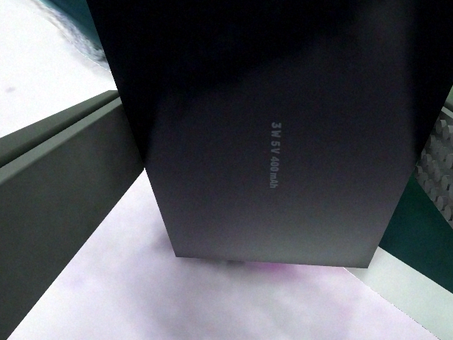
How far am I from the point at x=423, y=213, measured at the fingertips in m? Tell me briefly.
Estimated at 0.080 m.
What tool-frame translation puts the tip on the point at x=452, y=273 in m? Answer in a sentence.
Move 0.062 m to the right, 0.057 m down and 0.011 m forward.
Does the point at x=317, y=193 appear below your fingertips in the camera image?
Yes.
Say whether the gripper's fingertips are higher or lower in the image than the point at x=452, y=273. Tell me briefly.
In the image, the gripper's fingertips appear higher than the point at x=452, y=273.
